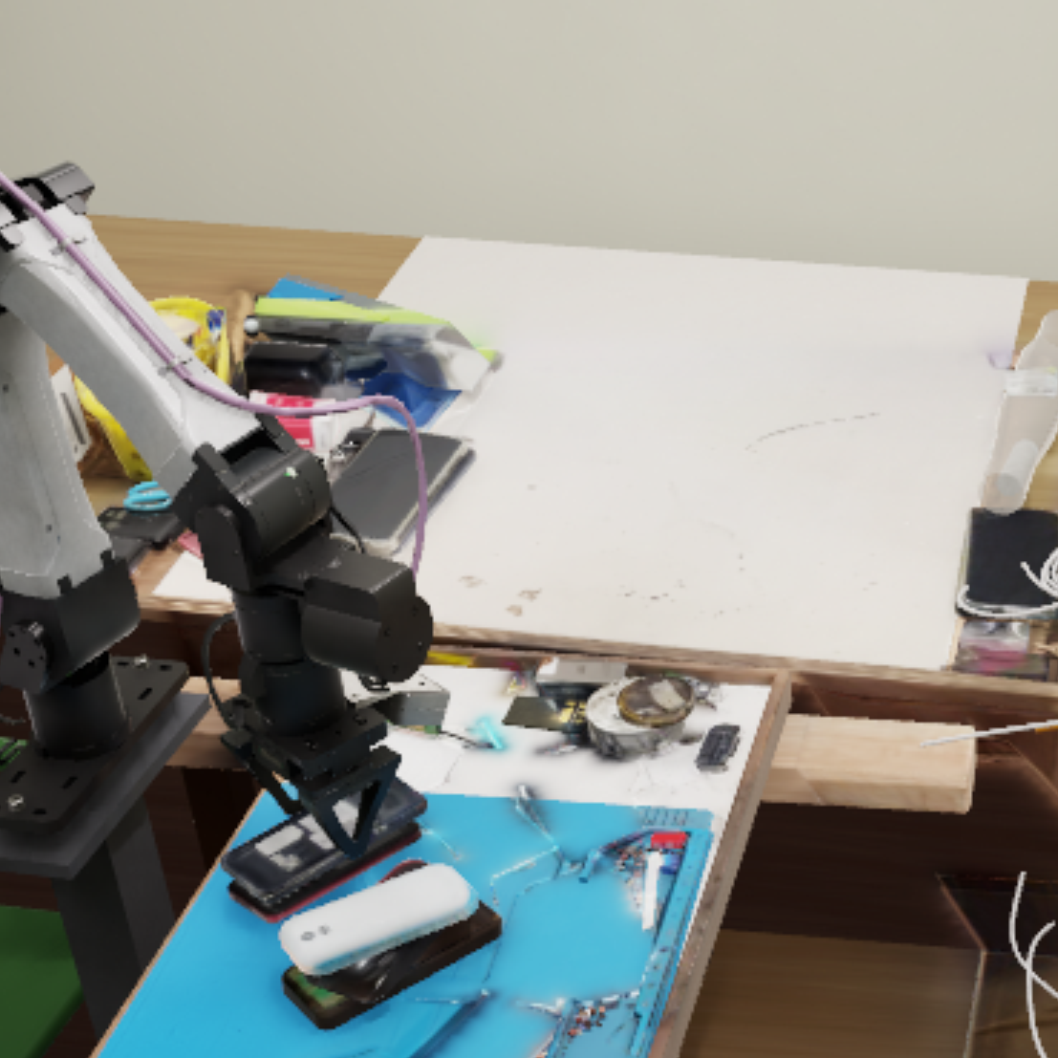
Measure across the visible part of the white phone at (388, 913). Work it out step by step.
Actual size ≈ 11.9 cm
Opposite edges: (287, 954), (466, 882)
Size in the image = √((466 − 287)² + (954 − 882)²) = 193 px
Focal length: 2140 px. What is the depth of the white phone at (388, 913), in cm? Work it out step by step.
Depth = focal length × actual size / size in the image = 2140 × 11.9 / 193 = 131.9 cm
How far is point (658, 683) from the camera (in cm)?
157.8
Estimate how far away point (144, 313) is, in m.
1.299
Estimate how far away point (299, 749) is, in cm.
135.6
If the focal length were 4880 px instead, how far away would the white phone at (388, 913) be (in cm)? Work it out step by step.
Depth = focal length × actual size / size in the image = 4880 × 11.9 / 193 = 300.9 cm
